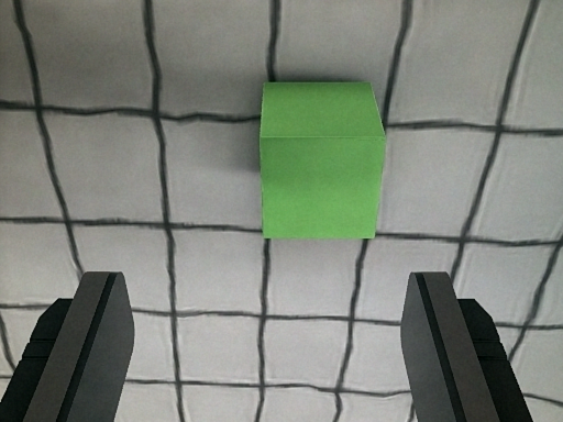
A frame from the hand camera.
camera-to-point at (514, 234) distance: 0.230 metres
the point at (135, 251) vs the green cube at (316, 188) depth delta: 0.064 metres
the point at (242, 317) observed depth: 0.259 metres
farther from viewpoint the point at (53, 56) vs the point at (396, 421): the point at (396, 421)
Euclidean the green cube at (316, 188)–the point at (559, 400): 0.194 metres
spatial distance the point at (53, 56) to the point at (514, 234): 0.177 metres
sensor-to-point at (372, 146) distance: 0.164 metres
